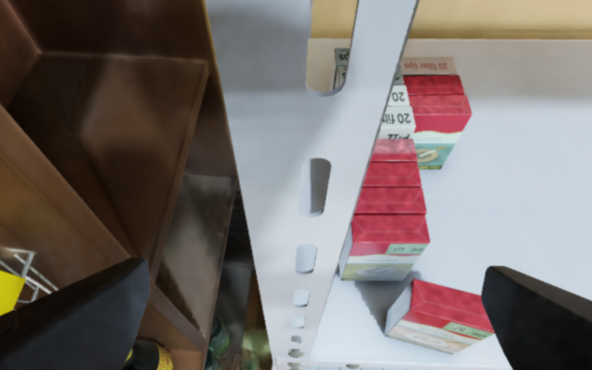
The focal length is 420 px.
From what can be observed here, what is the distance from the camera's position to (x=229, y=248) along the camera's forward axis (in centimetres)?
115.5

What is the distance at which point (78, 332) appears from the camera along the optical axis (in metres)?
0.075

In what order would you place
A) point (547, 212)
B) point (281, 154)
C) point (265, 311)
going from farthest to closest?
point (547, 212) → point (265, 311) → point (281, 154)

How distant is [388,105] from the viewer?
13.97 inches

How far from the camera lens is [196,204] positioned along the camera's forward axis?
0.802 m

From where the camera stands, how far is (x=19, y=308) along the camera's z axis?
0.239 feet

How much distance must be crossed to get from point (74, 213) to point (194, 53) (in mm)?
361

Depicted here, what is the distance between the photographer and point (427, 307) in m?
0.282

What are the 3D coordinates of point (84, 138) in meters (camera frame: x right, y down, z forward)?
(-0.262, -0.057, 0.510)

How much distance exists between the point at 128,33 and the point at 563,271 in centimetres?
56.2

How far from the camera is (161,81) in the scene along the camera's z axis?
562 mm

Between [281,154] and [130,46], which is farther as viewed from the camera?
[130,46]

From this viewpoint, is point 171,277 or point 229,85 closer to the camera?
point 229,85

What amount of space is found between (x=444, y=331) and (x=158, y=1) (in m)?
0.471

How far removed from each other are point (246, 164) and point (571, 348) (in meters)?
0.073

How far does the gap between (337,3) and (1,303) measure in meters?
0.470

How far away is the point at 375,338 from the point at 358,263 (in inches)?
2.68

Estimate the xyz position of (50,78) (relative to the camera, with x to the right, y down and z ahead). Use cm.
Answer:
(-33.7, -14.6, 56.4)

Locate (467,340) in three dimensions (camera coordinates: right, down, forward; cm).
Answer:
(12.1, 11.0, 30.4)

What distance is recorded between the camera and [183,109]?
53.5cm

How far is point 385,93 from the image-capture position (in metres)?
0.079

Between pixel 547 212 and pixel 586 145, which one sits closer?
pixel 547 212

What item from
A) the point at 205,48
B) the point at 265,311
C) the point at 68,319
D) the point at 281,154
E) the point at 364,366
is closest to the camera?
the point at 68,319
